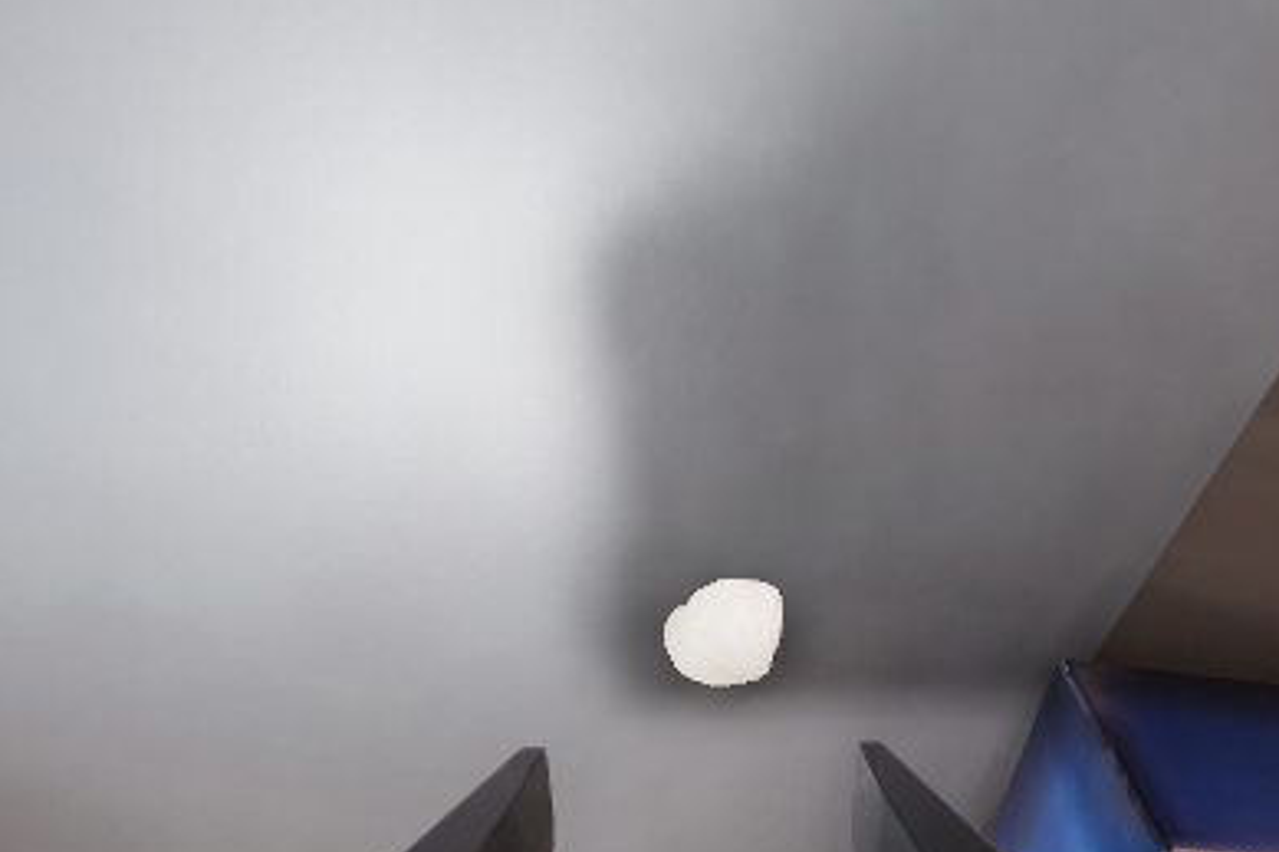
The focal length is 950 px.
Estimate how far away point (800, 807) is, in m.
0.17
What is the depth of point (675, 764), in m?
0.16
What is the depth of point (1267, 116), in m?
0.12
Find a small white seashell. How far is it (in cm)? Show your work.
Location: (741, 636)
Edge pixels: (664, 631), (778, 631)
Size in the image = 778 − 664 = 114 px
Real size ≈ 1.7 cm
Distance from the camera = focal length × real size / size in the image = 950 × 1.7 / 114 = 14.2 cm
